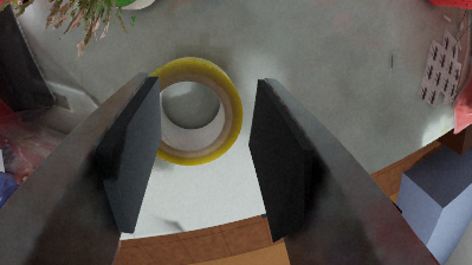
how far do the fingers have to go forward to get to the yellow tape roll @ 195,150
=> 0.141 m
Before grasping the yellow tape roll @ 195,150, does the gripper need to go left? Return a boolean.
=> true
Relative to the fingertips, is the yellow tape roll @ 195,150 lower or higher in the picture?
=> lower
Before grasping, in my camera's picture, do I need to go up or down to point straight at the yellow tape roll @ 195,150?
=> down
